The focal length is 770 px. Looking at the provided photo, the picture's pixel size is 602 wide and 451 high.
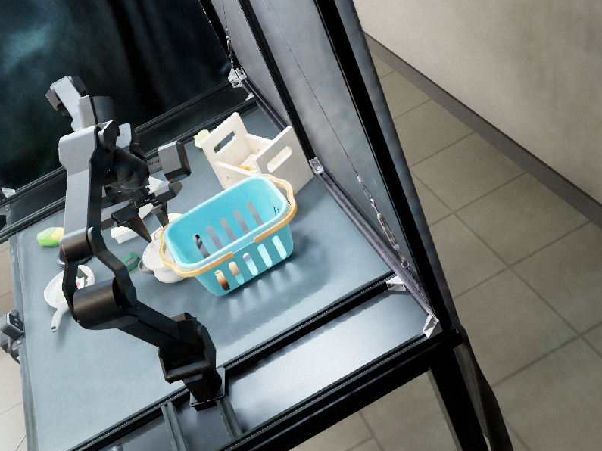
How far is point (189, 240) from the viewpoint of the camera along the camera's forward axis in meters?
1.588

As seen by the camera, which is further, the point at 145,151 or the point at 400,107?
the point at 400,107

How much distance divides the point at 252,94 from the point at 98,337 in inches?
32.64

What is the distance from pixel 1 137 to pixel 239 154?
2.328 ft

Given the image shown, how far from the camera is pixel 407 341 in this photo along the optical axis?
125.8 cm

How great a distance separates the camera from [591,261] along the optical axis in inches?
89.16

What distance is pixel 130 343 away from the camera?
152.9cm

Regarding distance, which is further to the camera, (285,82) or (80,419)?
(285,82)

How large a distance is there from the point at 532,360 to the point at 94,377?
119.1cm

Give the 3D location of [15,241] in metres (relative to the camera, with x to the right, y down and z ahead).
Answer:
(-0.737, 0.040, 1.991)

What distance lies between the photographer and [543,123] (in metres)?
2.374

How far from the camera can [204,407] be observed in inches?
52.18

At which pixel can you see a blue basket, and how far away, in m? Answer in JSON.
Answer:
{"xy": [267, 249], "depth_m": 1.500}

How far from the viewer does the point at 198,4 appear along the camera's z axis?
2078 millimetres

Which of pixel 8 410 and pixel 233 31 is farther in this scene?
pixel 8 410

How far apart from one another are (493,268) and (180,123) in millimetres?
1050

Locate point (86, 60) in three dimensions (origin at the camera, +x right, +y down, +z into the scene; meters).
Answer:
(-0.583, -0.448, 2.100)

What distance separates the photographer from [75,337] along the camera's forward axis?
1606 mm

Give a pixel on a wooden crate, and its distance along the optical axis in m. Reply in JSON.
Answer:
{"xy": [285, 160], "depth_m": 1.660}
